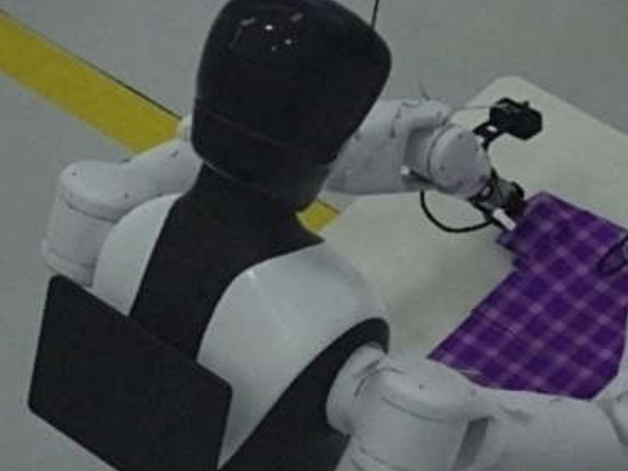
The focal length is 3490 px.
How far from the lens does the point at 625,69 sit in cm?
578.3

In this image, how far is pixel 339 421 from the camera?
3.728m

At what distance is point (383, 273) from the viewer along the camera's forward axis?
180.93 inches

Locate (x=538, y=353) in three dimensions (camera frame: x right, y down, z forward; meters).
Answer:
(0.287, 0.150, 4.447)

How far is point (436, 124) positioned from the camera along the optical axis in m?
4.347

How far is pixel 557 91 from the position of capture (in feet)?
18.924

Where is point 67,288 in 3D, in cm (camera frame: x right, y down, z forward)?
(-26.6, 5.7, 376.0)

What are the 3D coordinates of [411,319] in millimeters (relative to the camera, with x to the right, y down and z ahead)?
(127, 110, 4530)

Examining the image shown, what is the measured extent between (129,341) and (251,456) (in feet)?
0.614

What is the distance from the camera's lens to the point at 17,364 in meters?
5.485

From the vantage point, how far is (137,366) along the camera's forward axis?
12.178 ft

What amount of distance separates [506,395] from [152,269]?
404mm

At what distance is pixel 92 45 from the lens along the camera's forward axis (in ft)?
19.767

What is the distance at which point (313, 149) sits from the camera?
3.651 m

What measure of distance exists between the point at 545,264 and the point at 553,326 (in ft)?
0.338
